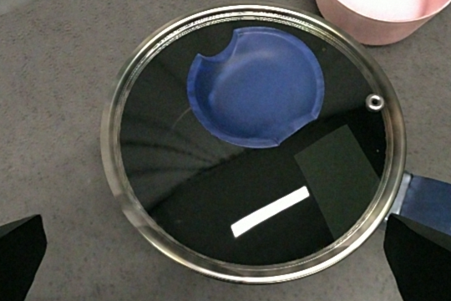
The real-world width of the glass pot lid is close to 17.1 cm.
Along the camera's viewing axis, the glass pot lid is 17.5 cm out.
